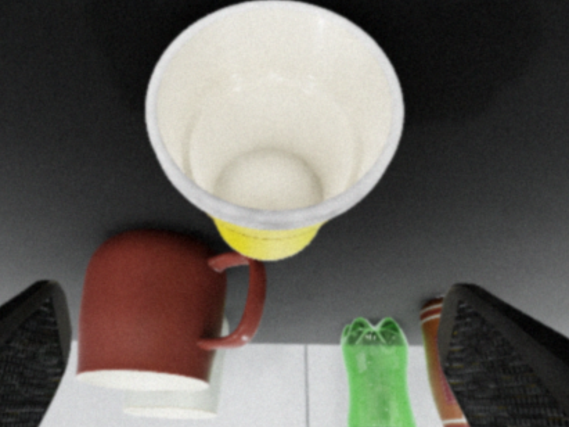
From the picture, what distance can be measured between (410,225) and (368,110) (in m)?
0.15

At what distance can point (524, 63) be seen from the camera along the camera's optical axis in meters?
0.18

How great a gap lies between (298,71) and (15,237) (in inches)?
9.49

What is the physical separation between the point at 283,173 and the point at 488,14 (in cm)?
9.9

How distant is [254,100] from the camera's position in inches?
7.21

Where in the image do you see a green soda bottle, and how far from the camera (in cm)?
(380, 384), 42.6 cm

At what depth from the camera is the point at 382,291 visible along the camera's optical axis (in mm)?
396

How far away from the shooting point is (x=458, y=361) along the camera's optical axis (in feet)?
0.36

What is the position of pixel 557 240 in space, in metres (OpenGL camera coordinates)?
(0.168, -0.017, -0.308)

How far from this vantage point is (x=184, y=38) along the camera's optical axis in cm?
14.1

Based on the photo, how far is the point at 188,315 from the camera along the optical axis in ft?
0.87

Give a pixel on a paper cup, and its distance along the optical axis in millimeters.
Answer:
(213,111), 174 millimeters

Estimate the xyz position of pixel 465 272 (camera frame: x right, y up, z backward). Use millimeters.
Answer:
(131, -43, -357)

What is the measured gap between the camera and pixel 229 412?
533 millimetres

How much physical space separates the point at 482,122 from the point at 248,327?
6.11 inches

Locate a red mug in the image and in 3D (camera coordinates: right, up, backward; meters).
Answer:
(134, 302), at (-0.084, -0.049, -0.257)

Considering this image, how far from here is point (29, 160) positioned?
8.96 inches
